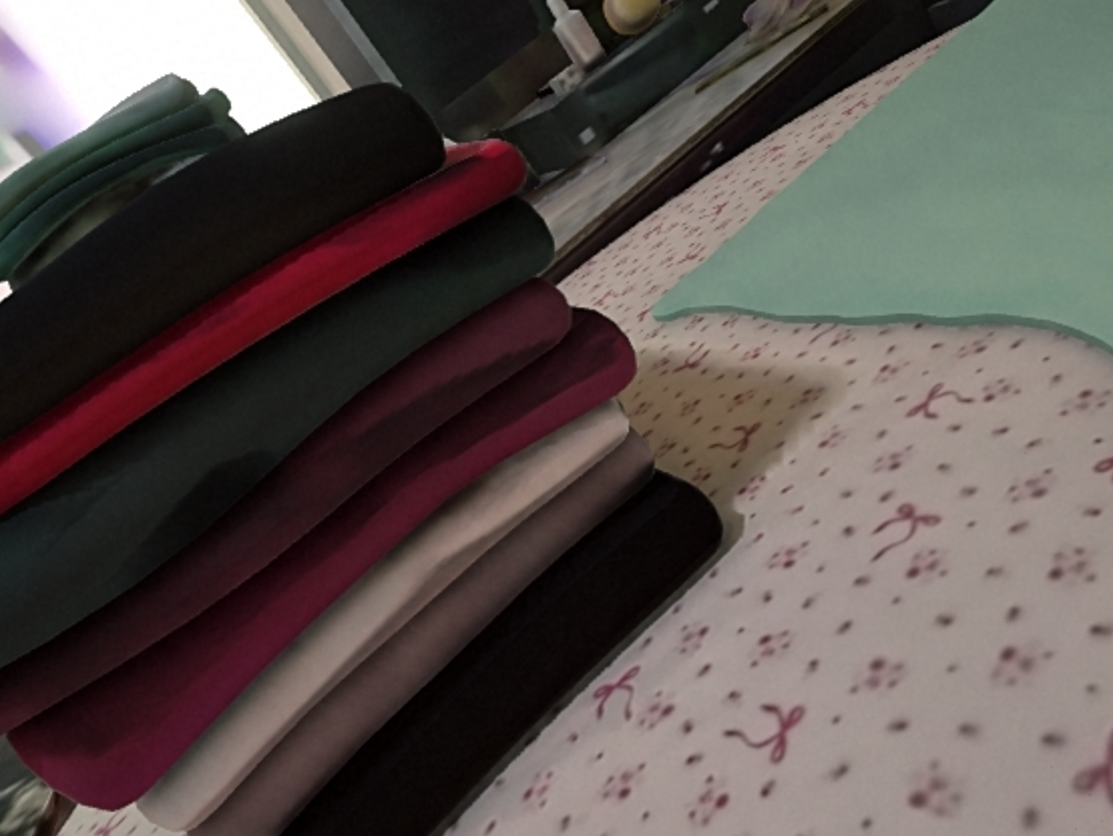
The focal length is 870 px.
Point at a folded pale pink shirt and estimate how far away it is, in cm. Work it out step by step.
Position in the image: (495, 501)
Opposite edges: (356, 580), (399, 628)
Apparent size = √((399 - 356)² + (628 - 580)²) = 64 px
Physical size ≈ 2.7 cm
Depth = focal length × physical size / apparent size = 870 × 2.7 / 64 = 36.7 cm
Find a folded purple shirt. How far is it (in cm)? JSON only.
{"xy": [13, 692], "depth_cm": 29.1}
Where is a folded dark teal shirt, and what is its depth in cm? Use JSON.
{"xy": [300, 372], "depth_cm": 31.2}
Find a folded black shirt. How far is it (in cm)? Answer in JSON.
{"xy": [250, 175], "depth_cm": 28.8}
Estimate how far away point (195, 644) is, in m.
0.322
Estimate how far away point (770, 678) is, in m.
0.325
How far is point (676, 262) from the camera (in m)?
0.760
